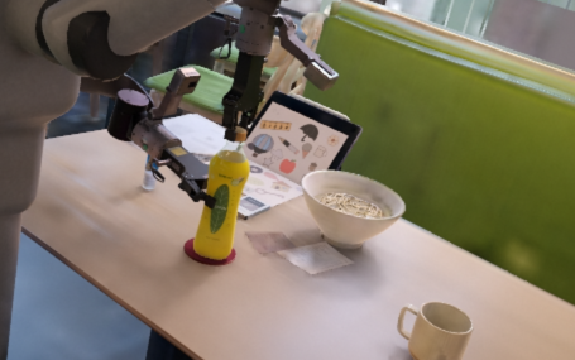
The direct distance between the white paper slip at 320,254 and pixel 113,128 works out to 0.4 m.
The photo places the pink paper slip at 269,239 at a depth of 1.4 m.
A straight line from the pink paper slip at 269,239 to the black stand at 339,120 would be 0.4 m long.
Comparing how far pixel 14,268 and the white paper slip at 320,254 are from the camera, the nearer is pixel 14,268.
